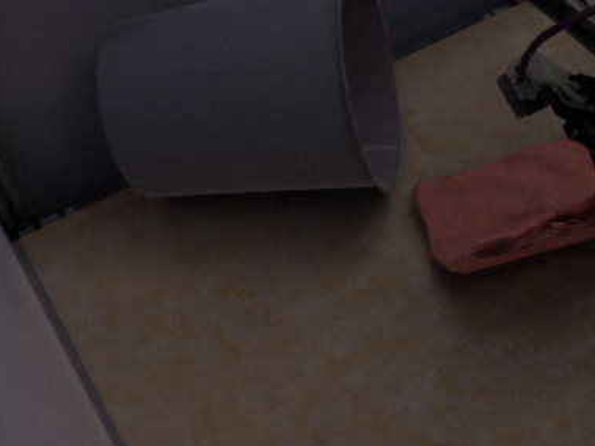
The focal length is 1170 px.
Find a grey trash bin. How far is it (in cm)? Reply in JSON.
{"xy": [165, 93], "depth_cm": 120.0}
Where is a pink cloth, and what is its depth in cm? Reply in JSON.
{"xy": [512, 222], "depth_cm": 123.7}
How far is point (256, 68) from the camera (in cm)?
117.7
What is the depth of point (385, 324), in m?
1.20
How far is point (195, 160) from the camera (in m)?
1.23
